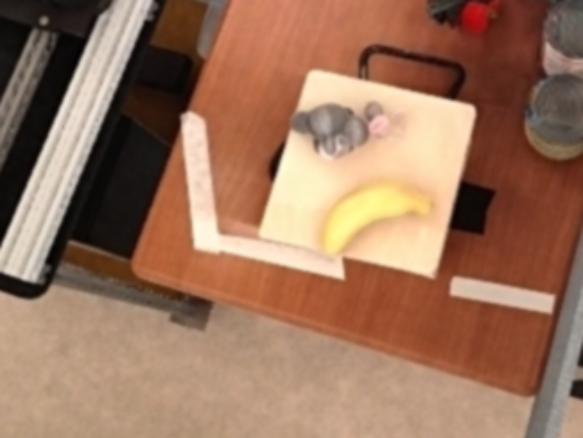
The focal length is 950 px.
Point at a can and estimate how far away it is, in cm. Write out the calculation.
Position in the image: (551, 130)
Opposite edges: (563, 73), (563, 159)
Size in pixels = 159 - 73 = 86 px
Actual size ≈ 7.9 cm
Depth = focal length * actual size / size in pixels = 950 * 7.9 / 86 = 87.3 cm
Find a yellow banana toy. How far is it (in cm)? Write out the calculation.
Position in the image: (354, 207)
Opposite edges: (323, 230), (415, 190)
Size in pixels = sqrt((415 - 323)^2 + (230 - 190)^2) = 100 px
Actual size ≈ 8.1 cm
Depth = focal length * actual size / size in pixels = 950 * 8.1 / 100 = 77.0 cm
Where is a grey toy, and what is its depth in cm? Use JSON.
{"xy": [348, 130], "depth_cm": 77.0}
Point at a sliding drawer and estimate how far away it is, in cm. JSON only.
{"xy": [408, 56], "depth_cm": 88.1}
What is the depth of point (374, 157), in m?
0.797
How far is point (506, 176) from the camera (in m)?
0.885
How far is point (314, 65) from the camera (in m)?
0.935
